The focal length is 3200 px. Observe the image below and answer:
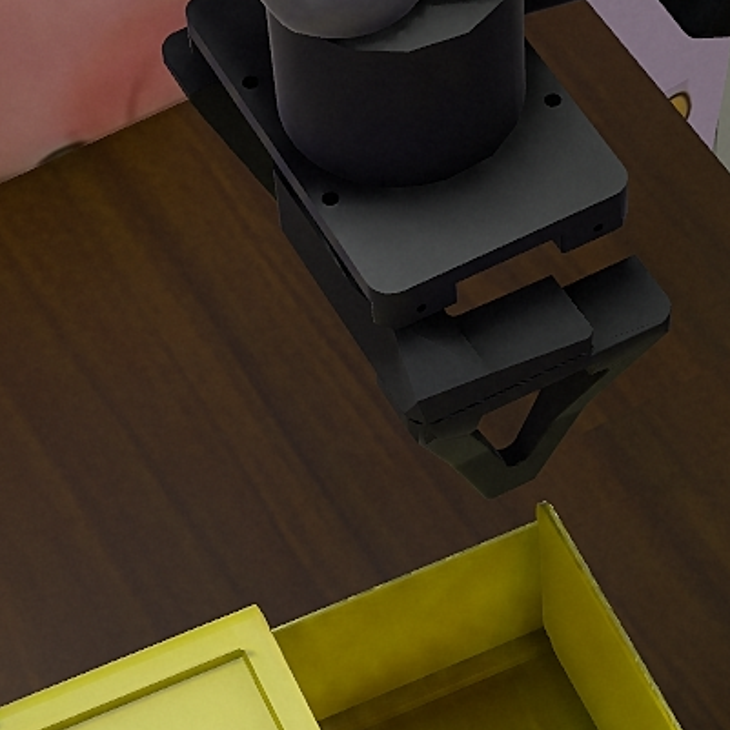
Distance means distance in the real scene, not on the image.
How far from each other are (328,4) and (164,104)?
0.56 m

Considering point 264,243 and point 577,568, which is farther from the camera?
point 264,243

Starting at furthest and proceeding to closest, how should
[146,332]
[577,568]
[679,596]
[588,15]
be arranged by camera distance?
[588,15]
[146,332]
[679,596]
[577,568]

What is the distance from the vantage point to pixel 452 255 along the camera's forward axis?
0.70 m

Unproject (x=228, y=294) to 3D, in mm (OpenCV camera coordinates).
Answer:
(-50, -26, 1169)

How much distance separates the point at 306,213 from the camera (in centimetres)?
72.0

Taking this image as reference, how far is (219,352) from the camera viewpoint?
1153 millimetres

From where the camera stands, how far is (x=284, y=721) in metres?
0.81

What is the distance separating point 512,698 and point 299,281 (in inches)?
12.37

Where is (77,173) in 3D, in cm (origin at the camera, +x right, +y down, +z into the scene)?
(-10.8, -7.2, 120.6)

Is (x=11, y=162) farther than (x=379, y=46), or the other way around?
(x=11, y=162)

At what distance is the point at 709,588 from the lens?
1083mm

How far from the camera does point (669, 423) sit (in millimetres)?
1124

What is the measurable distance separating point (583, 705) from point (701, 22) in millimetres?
231

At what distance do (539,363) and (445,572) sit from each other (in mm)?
154

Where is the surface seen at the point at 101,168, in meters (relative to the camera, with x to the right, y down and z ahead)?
(-0.099, -0.074, 1.207)

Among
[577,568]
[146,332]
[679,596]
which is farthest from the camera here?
[146,332]

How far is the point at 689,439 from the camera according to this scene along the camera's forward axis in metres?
1.12

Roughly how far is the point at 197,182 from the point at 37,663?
0.698ft

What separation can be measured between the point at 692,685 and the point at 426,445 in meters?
0.37

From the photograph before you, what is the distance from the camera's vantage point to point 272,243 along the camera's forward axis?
3.876 feet

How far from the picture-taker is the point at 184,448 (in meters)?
1.13

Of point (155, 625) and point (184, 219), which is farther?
point (184, 219)
